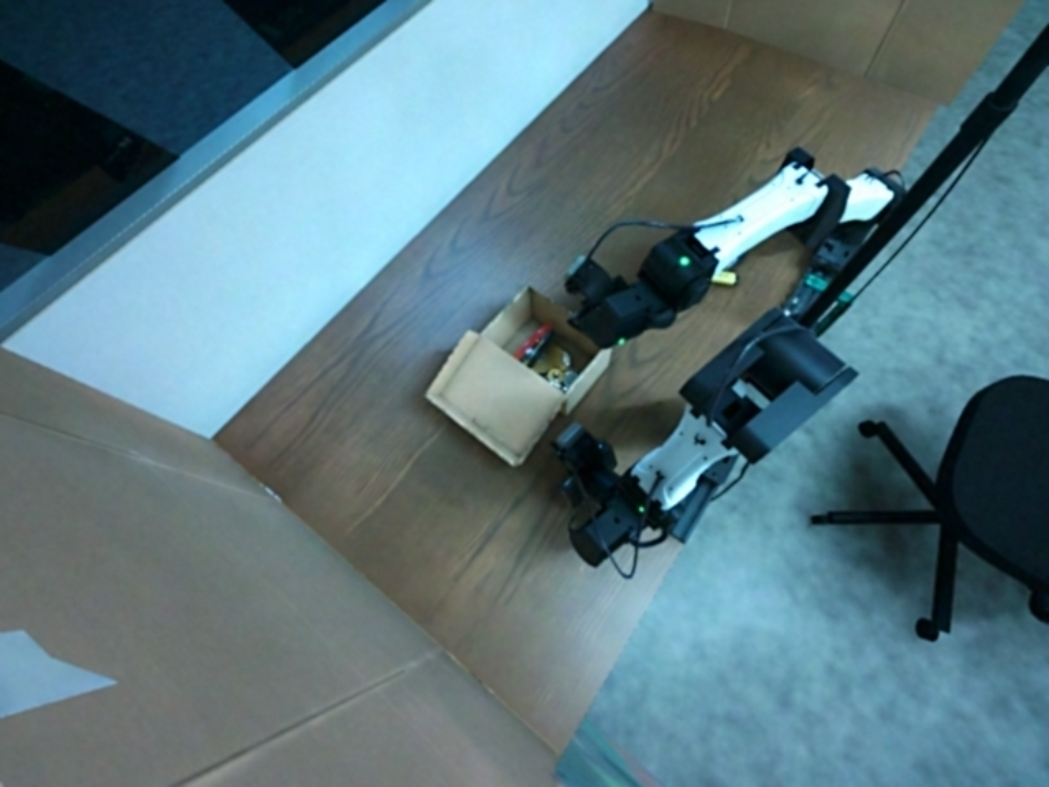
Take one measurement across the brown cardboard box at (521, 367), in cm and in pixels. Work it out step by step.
True size ≈ 28.4 cm
Edge pixels: (469, 431), (568, 311)
Size in pixels = √((568 − 469)² + (431 − 311)²) = 156 px
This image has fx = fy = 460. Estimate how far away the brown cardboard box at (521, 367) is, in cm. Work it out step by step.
Depth = focal length × true size / size in pixels = 460 × 28.4 / 156 = 83.7 cm
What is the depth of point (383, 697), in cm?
43.0
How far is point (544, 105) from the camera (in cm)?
118.8
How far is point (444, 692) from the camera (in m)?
0.552
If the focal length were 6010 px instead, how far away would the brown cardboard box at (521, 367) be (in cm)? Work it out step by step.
Depth = focal length × true size / size in pixels = 6010 × 28.4 / 156 = 1094.1 cm
